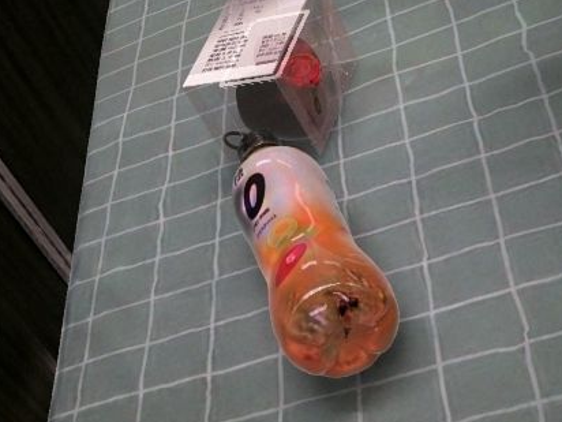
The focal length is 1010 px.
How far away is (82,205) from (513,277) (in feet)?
1.23

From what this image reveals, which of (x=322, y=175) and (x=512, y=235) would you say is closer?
(x=512, y=235)

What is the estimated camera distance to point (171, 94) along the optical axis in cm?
86.8

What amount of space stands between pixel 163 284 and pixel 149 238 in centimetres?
5.3

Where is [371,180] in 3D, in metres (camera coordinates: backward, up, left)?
(-0.685, 0.020, -0.061)

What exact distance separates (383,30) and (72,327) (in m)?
0.33

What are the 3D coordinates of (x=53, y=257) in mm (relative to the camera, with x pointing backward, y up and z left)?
(-1517, -70, 341)

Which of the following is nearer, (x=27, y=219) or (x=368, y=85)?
(x=368, y=85)

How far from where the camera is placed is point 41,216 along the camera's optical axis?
1.51 m

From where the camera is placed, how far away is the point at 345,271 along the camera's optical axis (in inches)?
21.55

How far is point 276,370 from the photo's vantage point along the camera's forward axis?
60.4cm

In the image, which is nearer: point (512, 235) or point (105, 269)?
point (512, 235)

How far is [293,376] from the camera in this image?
0.59m

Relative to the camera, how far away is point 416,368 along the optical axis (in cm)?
56.2

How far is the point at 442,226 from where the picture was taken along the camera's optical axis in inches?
24.74

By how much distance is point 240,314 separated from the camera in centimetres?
64.8

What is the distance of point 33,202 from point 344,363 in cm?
103.4
